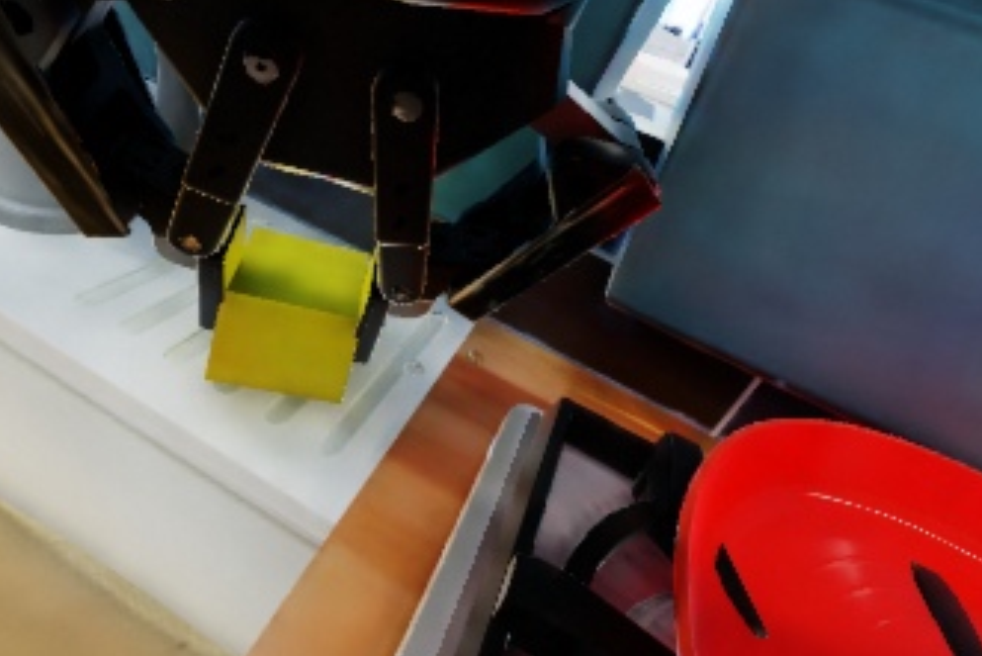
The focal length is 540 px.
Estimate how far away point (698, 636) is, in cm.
10.0
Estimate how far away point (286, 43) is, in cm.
8.9
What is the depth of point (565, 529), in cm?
13.7
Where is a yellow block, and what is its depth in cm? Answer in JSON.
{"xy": [265, 304], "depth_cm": 15.4}
